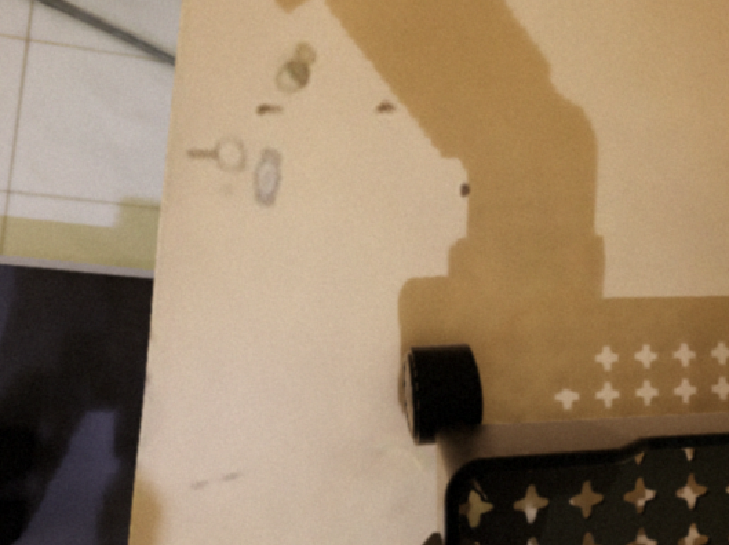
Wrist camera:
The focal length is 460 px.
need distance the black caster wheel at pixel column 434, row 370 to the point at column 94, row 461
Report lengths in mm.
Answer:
692
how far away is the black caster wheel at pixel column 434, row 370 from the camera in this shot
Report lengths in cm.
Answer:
21.5
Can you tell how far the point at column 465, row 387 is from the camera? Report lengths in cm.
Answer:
21.1
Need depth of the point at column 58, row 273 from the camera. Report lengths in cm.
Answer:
72.4
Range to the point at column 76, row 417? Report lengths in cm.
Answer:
73.1
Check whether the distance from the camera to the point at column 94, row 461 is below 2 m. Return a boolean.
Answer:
true
